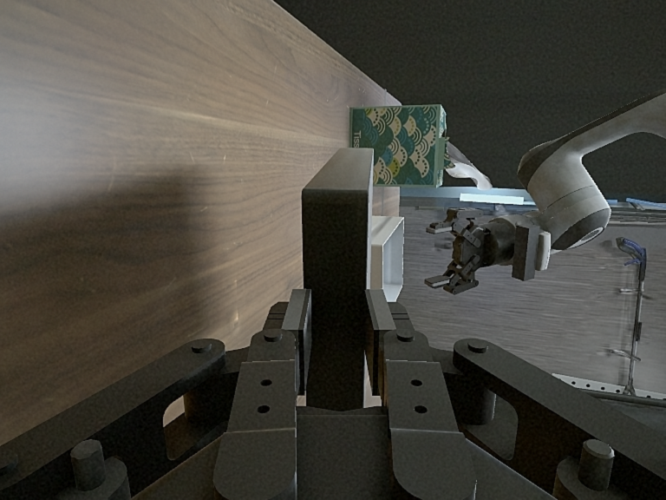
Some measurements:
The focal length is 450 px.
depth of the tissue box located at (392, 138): 62.4 centimetres.
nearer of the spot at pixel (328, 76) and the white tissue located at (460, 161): The spot at pixel (328, 76).
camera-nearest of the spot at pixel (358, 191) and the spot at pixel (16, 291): The spot at pixel (358, 191).
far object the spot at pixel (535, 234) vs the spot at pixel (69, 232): The spot at pixel (535, 234).
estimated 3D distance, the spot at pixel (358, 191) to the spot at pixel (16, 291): 14.9 centimetres.
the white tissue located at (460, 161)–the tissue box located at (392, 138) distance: 12.8 centimetres.
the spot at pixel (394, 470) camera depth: 6.6 centimetres.
